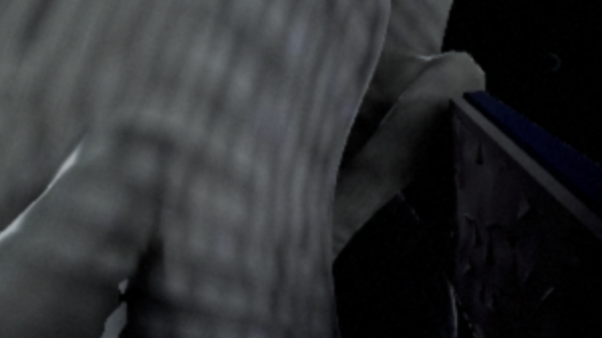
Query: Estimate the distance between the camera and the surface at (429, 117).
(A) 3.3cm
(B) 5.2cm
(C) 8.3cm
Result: (C) 8.3cm
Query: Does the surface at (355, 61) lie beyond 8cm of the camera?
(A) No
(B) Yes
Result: (A) No
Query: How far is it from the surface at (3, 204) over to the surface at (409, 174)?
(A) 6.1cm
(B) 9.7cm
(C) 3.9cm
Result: (A) 6.1cm
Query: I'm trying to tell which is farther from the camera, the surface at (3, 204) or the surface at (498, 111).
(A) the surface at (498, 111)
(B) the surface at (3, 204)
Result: (A) the surface at (498, 111)
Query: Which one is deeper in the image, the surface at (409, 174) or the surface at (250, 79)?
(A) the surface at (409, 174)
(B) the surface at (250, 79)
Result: (A) the surface at (409, 174)
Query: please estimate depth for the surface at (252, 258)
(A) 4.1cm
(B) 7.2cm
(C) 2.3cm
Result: (A) 4.1cm
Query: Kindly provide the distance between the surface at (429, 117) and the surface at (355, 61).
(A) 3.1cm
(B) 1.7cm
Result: (A) 3.1cm
